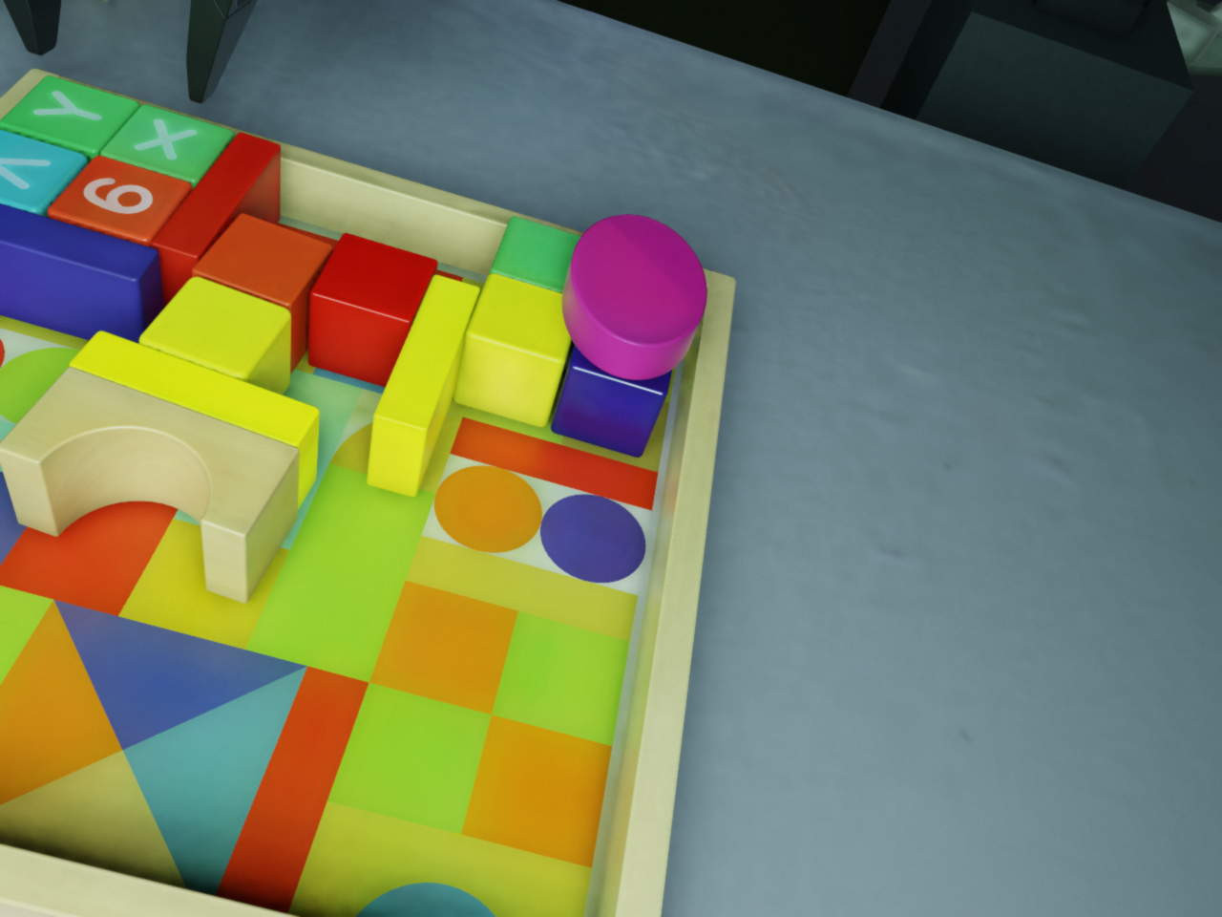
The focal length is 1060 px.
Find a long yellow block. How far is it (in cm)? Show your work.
Position in the image: (246, 396)
Edges: (103, 330), (316, 463)
Apparent size = √((316 − 103)² + (463 − 330)²) = 251 px
Real size ≈ 6.2 cm
Distance = focal length × real size / apparent size = 1060 × 6.2 / 251 = 26.2 cm
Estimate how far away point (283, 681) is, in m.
0.250
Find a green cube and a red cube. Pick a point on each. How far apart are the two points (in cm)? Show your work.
Green cube: pixel (179, 139), depth ≈ 31.9 cm
Red cube: pixel (373, 294), depth ≈ 29.7 cm
Offset in the image plane ≈ 8.1 cm
Depth offset = 31.9 − 29.7 = 2.2 cm
Straight-line distance = √(offset in the image plane² + depth offset²) = √(8.1² + 2.2²) = 8.4 cm
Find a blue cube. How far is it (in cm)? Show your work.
Position in the image: (606, 423)
Edges: (562, 387), (658, 415)
Apparent size = √((658 − 562)² + (415 − 387)²) = 100 px
Real size ≈ 2.9 cm
Distance = focal length × real size / apparent size = 1060 × 2.9 / 100 = 30.7 cm
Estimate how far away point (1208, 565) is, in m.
0.362
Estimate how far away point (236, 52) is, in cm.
41.6
